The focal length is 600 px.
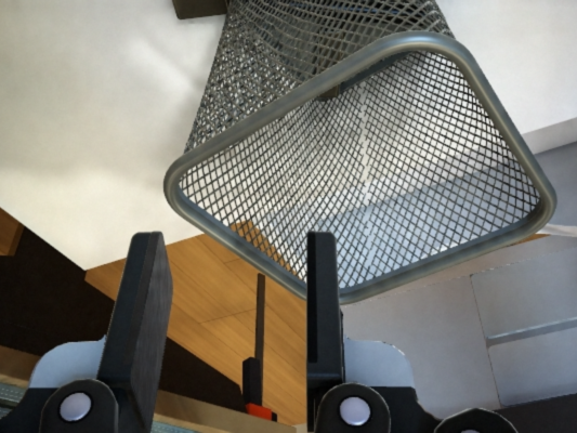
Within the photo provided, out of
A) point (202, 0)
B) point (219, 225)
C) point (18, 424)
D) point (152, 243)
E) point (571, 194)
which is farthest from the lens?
point (571, 194)

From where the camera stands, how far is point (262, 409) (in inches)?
33.37

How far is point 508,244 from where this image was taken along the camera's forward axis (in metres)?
0.204

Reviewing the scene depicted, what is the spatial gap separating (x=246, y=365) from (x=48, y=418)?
813mm

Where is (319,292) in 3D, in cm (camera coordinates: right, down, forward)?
(0.6, 1.5, 11.7)

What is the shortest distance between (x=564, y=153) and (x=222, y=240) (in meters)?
0.412

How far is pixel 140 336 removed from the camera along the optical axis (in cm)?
11.2

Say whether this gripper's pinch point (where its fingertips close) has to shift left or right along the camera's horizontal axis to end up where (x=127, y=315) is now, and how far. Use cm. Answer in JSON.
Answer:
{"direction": "left", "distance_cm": 1.9}

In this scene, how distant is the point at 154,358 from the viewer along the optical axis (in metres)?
0.123

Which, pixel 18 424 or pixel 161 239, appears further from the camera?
pixel 161 239

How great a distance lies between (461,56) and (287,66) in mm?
50

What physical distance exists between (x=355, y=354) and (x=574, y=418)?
1.407 metres

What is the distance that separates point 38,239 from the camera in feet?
2.241

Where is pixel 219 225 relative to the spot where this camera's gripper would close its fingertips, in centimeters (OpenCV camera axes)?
(-1.2, -0.7, 6.1)

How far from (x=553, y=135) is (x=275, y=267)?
38.2 cm

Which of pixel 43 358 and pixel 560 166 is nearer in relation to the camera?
pixel 43 358

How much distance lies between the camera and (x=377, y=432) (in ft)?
0.308

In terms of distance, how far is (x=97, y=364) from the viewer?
10.9 cm

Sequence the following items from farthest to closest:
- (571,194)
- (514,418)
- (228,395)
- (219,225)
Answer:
1. (514,418)
2. (228,395)
3. (571,194)
4. (219,225)

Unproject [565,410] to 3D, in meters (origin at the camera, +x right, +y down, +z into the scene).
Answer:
(0.614, 0.431, 1.323)

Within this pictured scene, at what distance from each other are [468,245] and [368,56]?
95 mm

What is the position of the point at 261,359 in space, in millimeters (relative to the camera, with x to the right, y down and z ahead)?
(-41, 217, 909)

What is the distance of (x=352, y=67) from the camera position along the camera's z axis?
5.72 inches

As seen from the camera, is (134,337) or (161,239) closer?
(134,337)

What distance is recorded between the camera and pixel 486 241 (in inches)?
8.16

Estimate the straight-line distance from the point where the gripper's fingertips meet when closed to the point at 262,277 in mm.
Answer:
869

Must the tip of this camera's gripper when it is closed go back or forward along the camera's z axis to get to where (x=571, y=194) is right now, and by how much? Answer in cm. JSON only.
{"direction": "forward", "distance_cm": 34.9}
